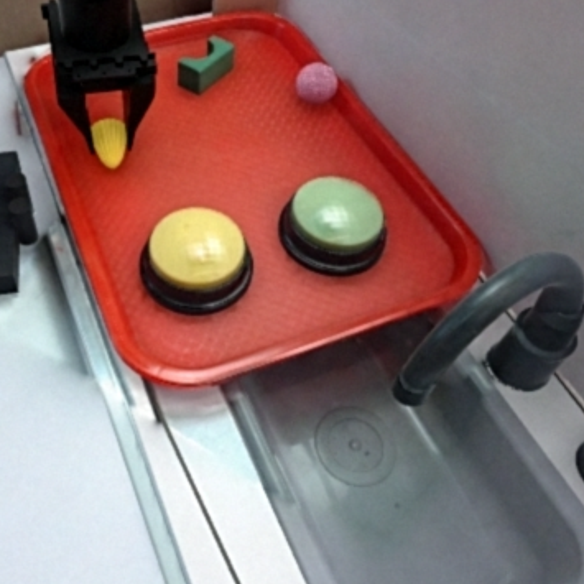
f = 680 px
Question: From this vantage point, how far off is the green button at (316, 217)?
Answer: 21.0 inches

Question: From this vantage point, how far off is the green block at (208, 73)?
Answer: 25.5 inches

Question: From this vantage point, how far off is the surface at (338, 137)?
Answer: 25.3 inches

